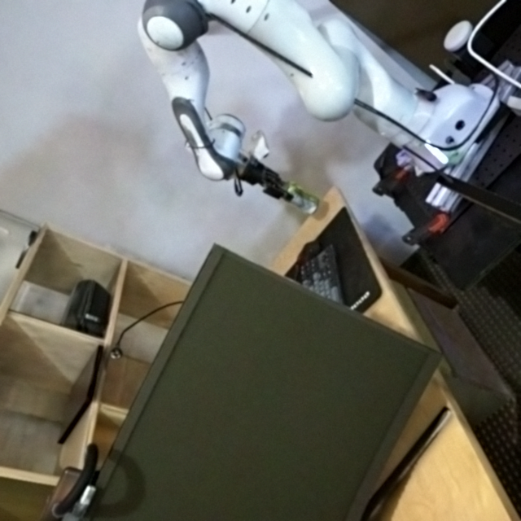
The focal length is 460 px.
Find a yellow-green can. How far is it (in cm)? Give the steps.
Pixel: (308, 203)
Edge pixels: (294, 207), (305, 189)
Size in the image = √((305 − 294)² + (207 − 189)²) = 21 px
Actual size ≈ 6.2 cm
Distance from the camera = focal length × actual size / size in the image = 460 × 6.2 / 21 = 135.8 cm
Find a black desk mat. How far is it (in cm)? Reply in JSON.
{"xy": [360, 279], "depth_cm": 119.9}
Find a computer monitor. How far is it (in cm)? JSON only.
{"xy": [312, 413], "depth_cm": 70.5}
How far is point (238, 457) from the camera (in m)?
0.682
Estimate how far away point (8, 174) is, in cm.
172.1
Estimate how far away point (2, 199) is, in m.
1.777
